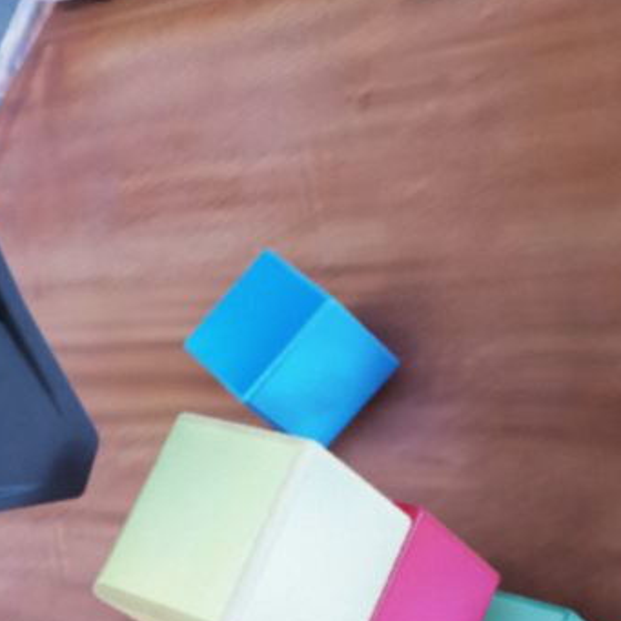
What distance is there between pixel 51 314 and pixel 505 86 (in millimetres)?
147

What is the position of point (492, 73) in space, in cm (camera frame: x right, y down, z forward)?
(4.5, -5.8, 34.3)

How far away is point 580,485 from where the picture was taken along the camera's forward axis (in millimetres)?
266

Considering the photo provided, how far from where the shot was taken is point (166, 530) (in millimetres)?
194

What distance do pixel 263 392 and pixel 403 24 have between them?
13.1 cm

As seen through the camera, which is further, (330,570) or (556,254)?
(556,254)

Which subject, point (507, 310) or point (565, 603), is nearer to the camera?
point (565, 603)

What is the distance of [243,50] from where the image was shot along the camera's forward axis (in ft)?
1.34

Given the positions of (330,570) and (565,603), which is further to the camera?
(565,603)

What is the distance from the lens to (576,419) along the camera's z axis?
0.901ft

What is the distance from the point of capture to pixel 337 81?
0.38 meters

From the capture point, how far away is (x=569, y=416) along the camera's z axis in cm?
27.6

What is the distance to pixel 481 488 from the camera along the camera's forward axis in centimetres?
27.8

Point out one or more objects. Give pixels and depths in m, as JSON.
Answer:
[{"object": "pale yellow block", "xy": [252, 538], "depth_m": 0.185}, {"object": "blue cube", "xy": [246, 334], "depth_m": 0.298}]

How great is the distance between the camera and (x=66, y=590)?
331mm

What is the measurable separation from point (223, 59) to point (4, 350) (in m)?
0.22

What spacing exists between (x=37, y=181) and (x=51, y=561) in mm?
145

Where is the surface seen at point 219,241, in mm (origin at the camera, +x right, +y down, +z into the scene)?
(-25, -19, 369)
